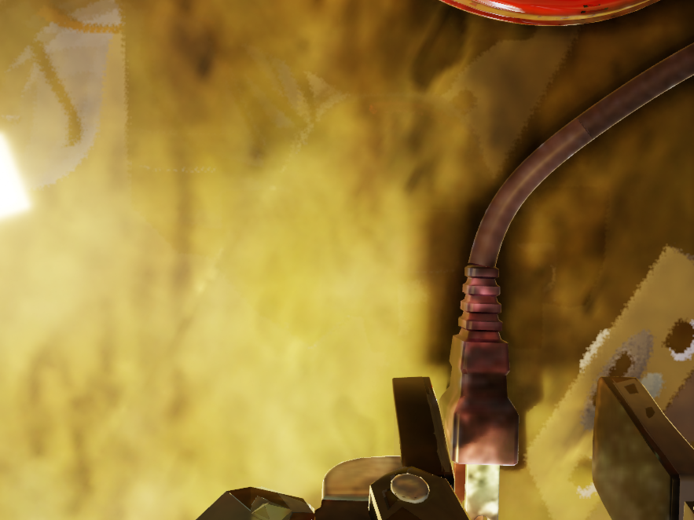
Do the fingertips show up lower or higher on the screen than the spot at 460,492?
Higher.
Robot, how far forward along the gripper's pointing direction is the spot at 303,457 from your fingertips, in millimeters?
32 mm.
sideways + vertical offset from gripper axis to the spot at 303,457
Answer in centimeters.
3.9 cm left and 2.3 cm down.
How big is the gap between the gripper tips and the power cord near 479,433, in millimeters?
13 mm.
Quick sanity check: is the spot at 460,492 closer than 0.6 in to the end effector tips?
No.
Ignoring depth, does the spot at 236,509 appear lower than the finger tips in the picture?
Yes.
